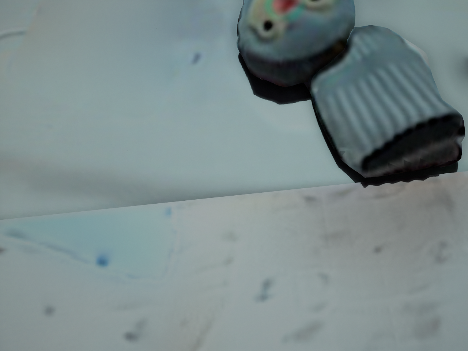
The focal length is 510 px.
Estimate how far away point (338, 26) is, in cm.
19.7
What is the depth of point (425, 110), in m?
0.183
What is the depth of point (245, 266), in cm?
17.8
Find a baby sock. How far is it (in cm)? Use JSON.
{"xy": [390, 91], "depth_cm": 19.0}
